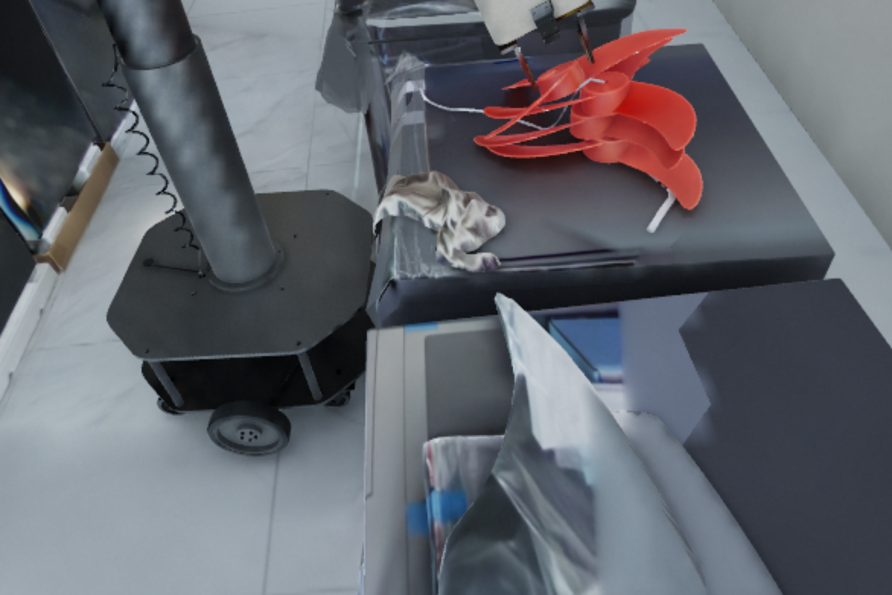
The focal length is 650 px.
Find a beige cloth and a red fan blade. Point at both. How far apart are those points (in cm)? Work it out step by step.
Beige cloth: pixel (434, 197), depth ≈ 96.1 cm
Red fan blade: pixel (573, 72), depth ≈ 98.4 cm
Offset in the image plane ≈ 28.3 cm
Depth offset = 98.4 - 96.1 = 2.3 cm
Distance = √(offset in the image plane² + depth offset²) = √(28.3² + 2.3²) = 28.4 cm
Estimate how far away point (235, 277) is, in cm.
156.7
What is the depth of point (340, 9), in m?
1.276
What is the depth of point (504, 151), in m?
1.011
